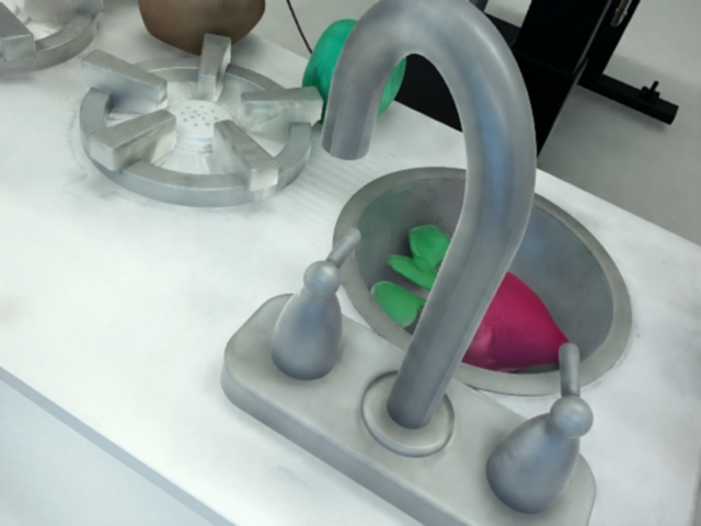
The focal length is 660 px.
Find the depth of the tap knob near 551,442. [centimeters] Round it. Its depth is about 23 centimetres.
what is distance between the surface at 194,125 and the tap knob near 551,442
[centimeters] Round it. 26 centimetres
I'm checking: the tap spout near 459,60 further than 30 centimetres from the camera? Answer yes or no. No.
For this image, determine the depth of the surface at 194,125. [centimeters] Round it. 38 centimetres from the camera.
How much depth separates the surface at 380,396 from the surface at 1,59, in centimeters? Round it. Looks like 12 centimetres.
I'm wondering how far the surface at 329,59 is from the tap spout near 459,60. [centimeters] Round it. It comes to 23 centimetres.
